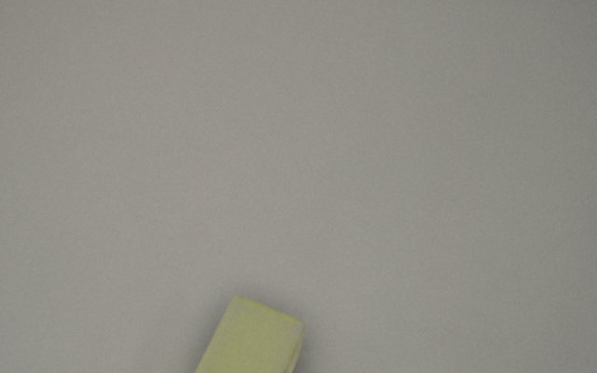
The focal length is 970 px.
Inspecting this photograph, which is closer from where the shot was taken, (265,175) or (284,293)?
(284,293)

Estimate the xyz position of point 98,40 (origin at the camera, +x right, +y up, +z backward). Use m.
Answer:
(-0.064, 0.046, -0.308)

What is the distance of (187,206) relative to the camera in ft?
0.912

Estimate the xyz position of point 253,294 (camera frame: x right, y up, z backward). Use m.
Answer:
(-0.012, -0.029, -0.265)

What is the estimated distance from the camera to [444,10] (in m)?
0.328

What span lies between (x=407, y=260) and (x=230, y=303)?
0.192ft

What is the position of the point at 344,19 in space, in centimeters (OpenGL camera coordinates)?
(1.5, 5.6, -32.2)

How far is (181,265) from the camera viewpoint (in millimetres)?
268

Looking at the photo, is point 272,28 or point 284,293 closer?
point 284,293

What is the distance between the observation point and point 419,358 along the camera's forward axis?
10.20 inches

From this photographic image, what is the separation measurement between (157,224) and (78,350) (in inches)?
1.67

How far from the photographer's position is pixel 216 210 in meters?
0.278

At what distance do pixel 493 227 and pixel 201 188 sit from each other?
0.282 ft

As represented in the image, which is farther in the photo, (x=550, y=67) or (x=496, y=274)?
(x=550, y=67)

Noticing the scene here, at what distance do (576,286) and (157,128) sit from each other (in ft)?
0.429

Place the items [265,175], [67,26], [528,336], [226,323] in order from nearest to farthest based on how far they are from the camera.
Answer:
[226,323], [528,336], [265,175], [67,26]

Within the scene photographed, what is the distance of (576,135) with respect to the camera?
0.996 feet

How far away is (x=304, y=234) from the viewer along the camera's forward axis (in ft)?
0.907

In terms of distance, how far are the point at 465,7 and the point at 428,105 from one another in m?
0.045

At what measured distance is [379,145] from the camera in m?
0.295

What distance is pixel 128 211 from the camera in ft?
0.904

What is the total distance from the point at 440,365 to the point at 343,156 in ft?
0.231

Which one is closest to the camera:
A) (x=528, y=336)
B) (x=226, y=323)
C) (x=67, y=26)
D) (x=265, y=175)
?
(x=226, y=323)
